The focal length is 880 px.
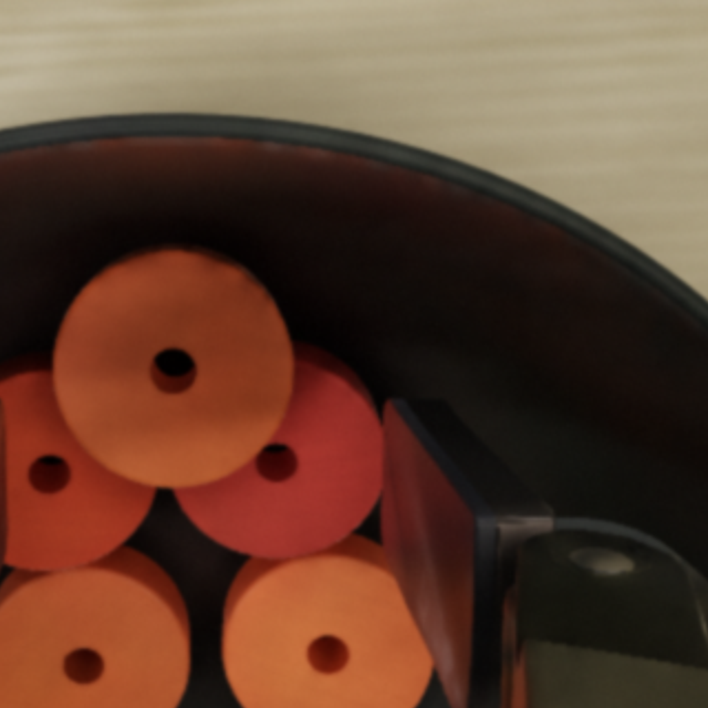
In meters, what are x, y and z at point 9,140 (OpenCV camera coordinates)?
(-0.032, -0.019, 0.076)

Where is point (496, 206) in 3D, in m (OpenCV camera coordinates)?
(0.014, -0.015, 0.091)

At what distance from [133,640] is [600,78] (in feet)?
0.408

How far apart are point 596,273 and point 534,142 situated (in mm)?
61

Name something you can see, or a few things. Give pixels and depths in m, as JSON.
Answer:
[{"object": "orange ring", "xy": [155, 441], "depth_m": 0.133}]

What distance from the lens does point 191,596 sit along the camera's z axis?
0.169 meters

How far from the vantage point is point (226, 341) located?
0.432 feet

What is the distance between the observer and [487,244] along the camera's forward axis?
0.115 m

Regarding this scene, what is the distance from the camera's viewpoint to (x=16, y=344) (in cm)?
14.6

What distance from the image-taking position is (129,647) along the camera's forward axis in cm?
15.8

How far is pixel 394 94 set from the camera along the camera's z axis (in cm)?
14.7

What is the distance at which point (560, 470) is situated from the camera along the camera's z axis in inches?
6.15

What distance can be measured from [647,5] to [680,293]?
80mm

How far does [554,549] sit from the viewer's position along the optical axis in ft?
0.261
